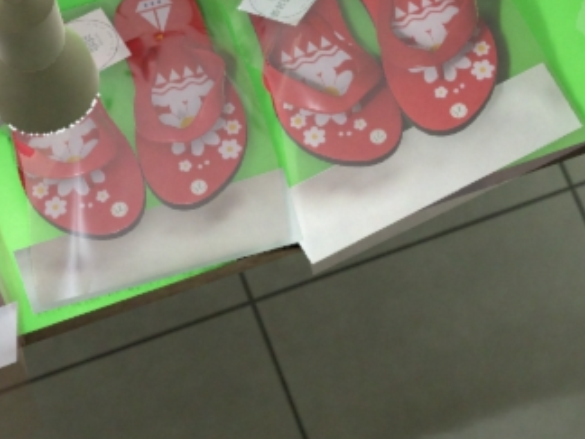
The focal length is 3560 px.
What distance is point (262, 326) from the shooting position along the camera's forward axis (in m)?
3.138

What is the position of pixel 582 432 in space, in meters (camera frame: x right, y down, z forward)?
(0.249, 0.183, 3.065)

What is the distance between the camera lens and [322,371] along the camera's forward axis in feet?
10.213

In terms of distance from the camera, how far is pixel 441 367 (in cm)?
310.4

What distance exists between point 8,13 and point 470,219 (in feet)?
4.576

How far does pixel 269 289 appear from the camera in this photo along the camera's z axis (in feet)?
10.345

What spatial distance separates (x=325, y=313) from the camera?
10.295ft

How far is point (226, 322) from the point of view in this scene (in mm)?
3143

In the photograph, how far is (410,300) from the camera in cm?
313.6

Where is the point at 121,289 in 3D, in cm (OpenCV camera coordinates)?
(-11.2, 4.6, 233.9)

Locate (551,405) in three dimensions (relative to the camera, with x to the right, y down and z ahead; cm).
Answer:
(22.4, 16.1, 307.9)

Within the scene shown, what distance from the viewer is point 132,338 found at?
314.4 cm

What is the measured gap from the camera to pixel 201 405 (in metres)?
3.108
